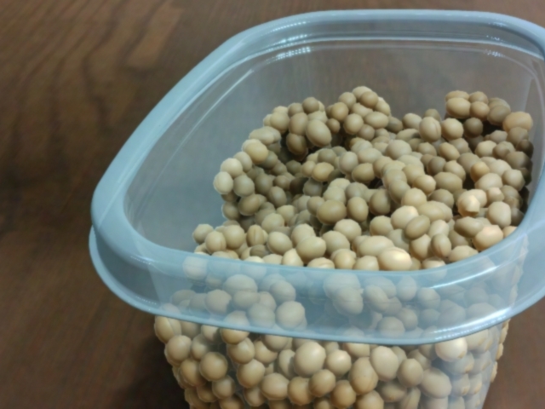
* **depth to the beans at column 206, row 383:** 21.9 centimeters
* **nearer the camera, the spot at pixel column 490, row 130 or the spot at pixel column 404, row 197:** the spot at pixel column 404, row 197
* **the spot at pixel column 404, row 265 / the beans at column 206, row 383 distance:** 5.8 centimeters
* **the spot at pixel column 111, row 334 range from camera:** 29.0 centimeters
